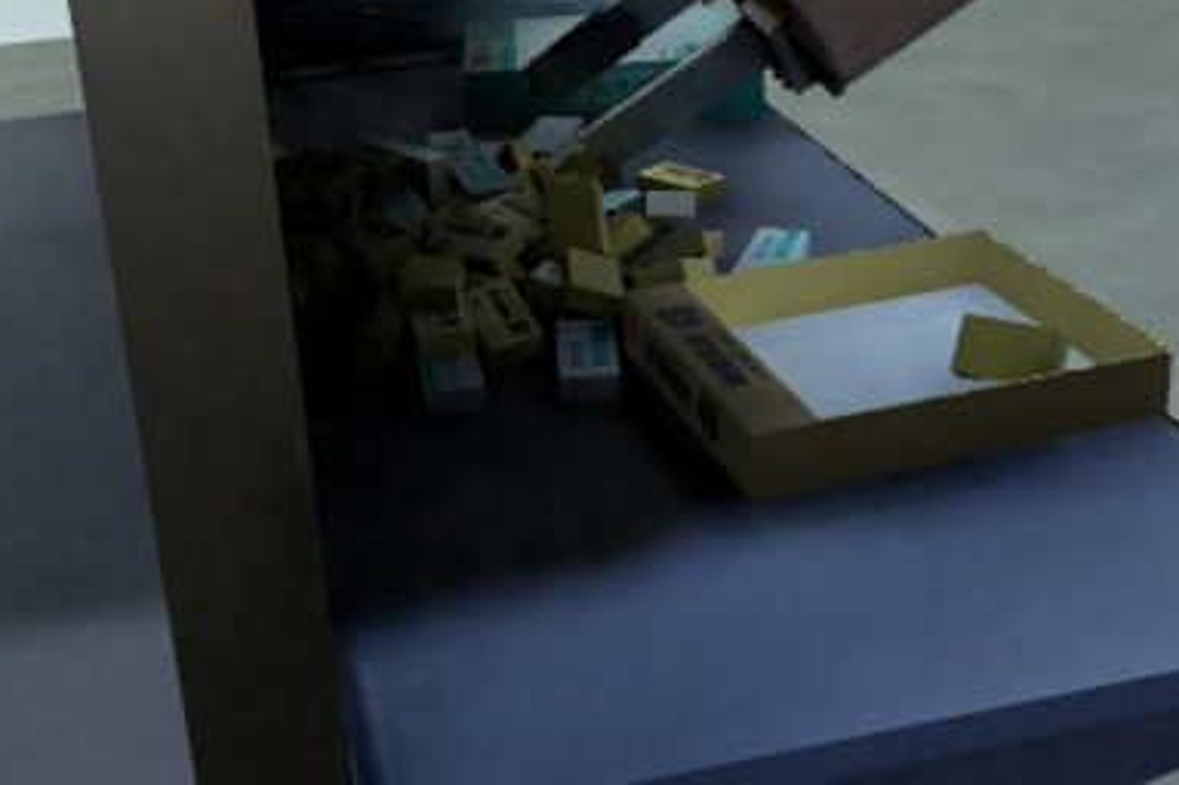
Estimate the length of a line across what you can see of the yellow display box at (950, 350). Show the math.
Real size ≈ 16.5 cm
Endpoints: (668, 399), (1125, 320)
Apparent size = √((1125 - 668)² + (399 - 320)²) = 464 px
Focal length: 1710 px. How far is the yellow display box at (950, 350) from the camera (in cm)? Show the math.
Distance from the camera = focal length · real size / apparent size = 1710 · 16.5 / 464 = 60.8 cm
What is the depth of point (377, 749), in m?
0.445
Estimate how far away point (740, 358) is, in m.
0.592
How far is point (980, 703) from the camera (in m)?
0.448
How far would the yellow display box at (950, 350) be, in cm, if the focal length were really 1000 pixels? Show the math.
Distance from the camera = focal length · real size / apparent size = 1000 · 16.5 / 464 = 35.6 cm
